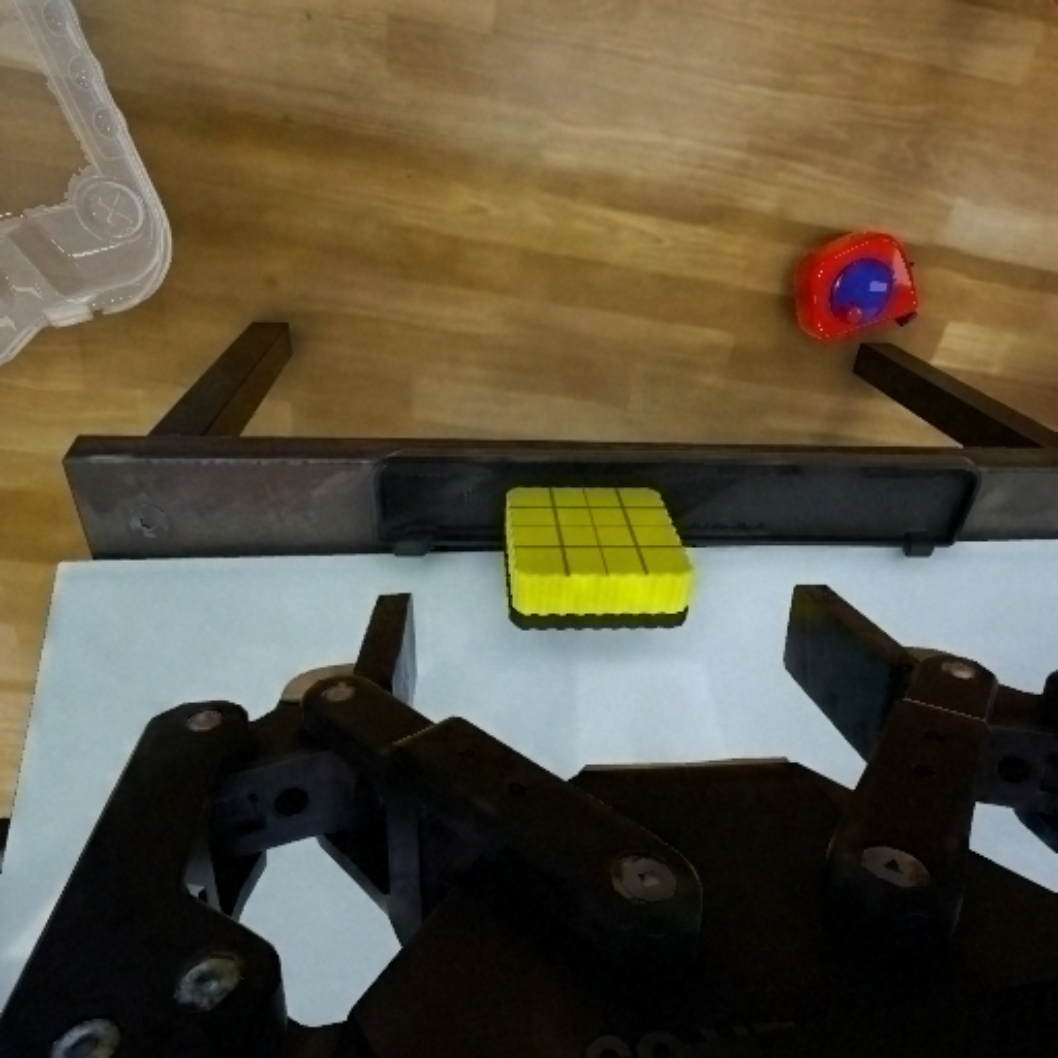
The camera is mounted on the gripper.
Can you estimate how wide the yellow block seen at x=633, y=538 actually is, in millimetres?
=> 56 mm
Estimate, in the real 3D scene, the distance from the red toy tape measure seen at x=835, y=275 to the yellow block seen at x=633, y=538. Give it in millimetres.
=> 254 mm
If I'm looking through this camera, how far away is the yellow block seen at x=633, y=538, in millimetres?
=> 210 mm
